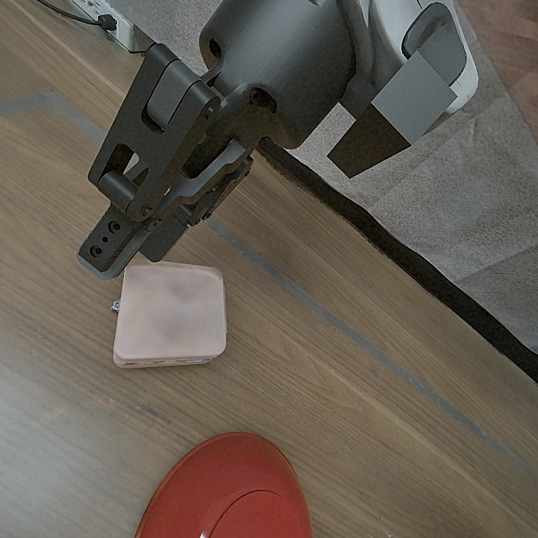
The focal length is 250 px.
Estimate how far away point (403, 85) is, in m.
0.103
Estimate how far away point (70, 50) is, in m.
0.407
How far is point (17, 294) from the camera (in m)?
0.234
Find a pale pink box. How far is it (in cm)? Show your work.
Position in the image: (157, 329)
Edge pixels: (118, 314), (225, 307)
Size in pixels = √((225 − 118)² + (314 − 307)²) = 107 px
Real size ≈ 9.8 cm
Distance = focal length × real size ÷ size in pixels = 250 × 9.8 ÷ 107 = 22.9 cm
